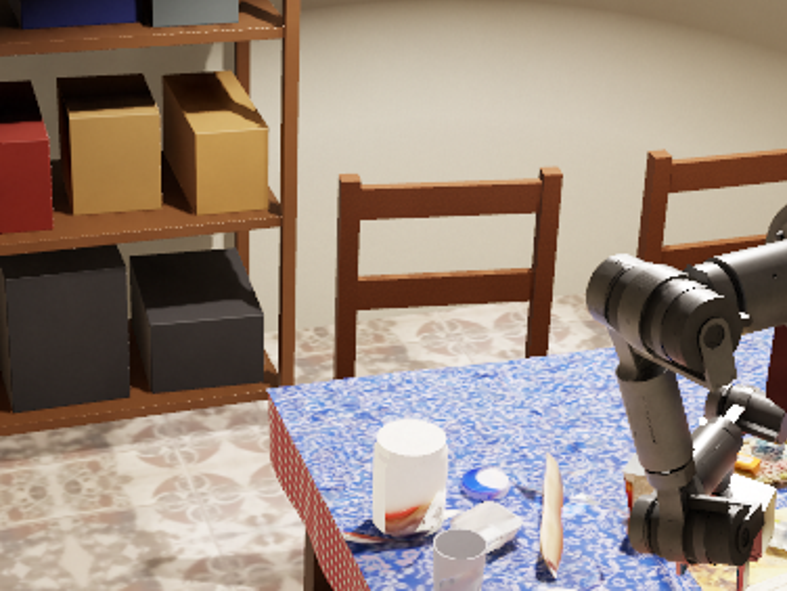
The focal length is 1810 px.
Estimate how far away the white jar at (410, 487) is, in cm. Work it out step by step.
Actual size ≈ 16.7 cm
Opposite edges: (410, 419), (410, 538)
Size in pixels = 538 − 419 = 119 px
Distance from the camera = focal length × actual size ÷ size in pixels = 1810 × 16.7 ÷ 119 = 254.0 cm
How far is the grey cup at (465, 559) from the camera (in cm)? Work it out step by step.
Actual size ≈ 6.7 cm
Opposite edges: (433, 559), (485, 559)
Size in pixels = 485 − 433 = 52 px
Distance from the camera = focal length × actual size ÷ size in pixels = 1810 × 6.7 ÷ 52 = 233.2 cm
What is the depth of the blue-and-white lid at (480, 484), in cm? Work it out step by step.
Actual size ≈ 7.1 cm
Opposite edges: (460, 484), (508, 484)
Size in pixels = 508 − 460 = 48 px
Distance from the camera = focal length × actual size ÷ size in pixels = 1810 × 7.1 ÷ 48 = 267.7 cm
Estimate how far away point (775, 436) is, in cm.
208.0
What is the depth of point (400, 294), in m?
3.28
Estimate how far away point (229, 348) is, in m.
3.94
